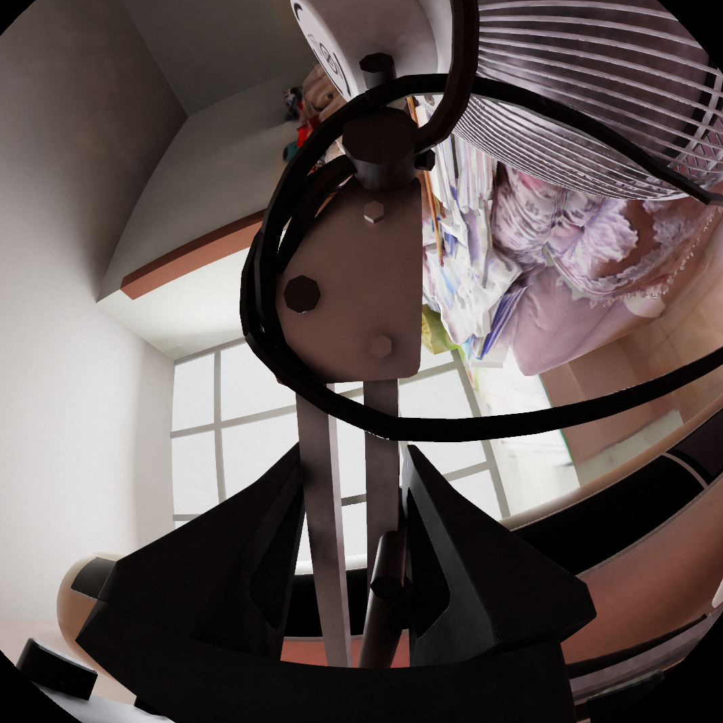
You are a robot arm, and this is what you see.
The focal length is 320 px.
Is the black power cord at pixel (x=462, y=16) located more distant from the camera compared to the spot at (x=345, y=47)? (yes/no)
No

The spot at (x=576, y=235) or the spot at (x=418, y=435), which one's closer?
The spot at (x=418, y=435)

What is the distance between the camera and the spot at (x=415, y=537)? Report lengths in mm.
Approx. 86 millimetres

